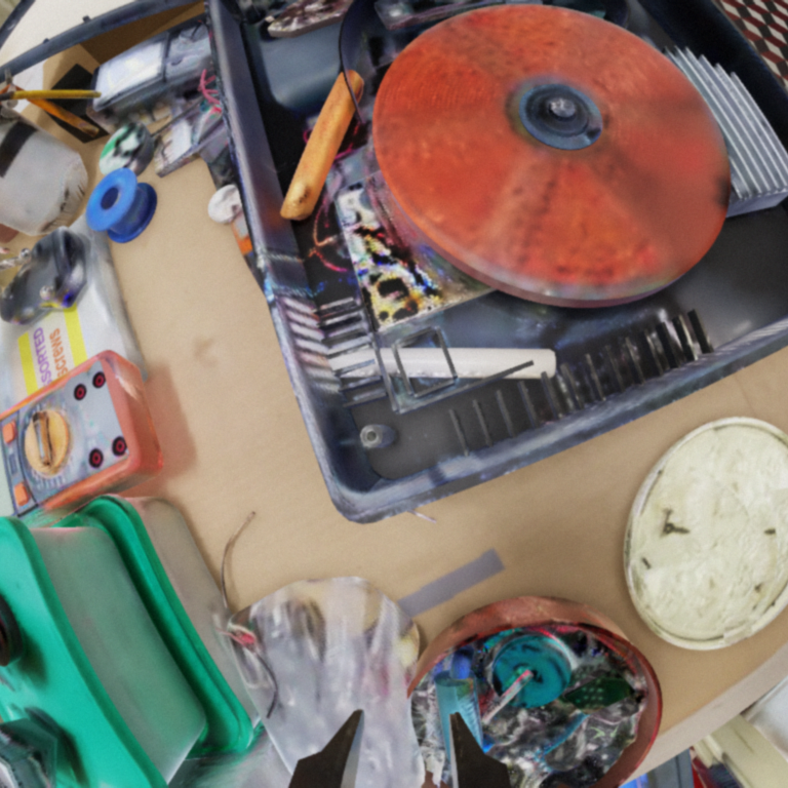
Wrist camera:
- lateral correction for the orange digital multimeter located at (x=5, y=467): Left
- the surface at (x=119, y=478) approach depth from the gripper tips: 9.7 centimeters
- in-plane offset from the gripper axis to the orange stick: 4.4 centimeters to the left, 22.9 centimeters up
- shift to point the jaws at the round lid located at (x=708, y=503): 18.1 centimeters to the right, 3.8 centimeters up
- the orange stick forward separation from the gripper tips along the gripper's axis: 7.5 centimeters
- the round lid located at (x=708, y=503) depth from viewpoint: 24.4 centimeters
